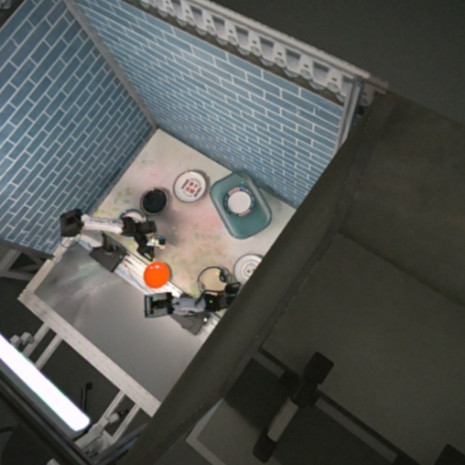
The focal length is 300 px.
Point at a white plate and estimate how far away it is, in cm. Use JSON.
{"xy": [243, 196], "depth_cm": 167.5}
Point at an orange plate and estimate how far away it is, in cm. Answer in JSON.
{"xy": [156, 280], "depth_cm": 165.4}
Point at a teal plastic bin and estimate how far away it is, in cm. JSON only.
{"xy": [243, 228], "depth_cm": 164.4}
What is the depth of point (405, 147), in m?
0.802
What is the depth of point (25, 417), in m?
0.625
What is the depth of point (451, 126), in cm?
66.4
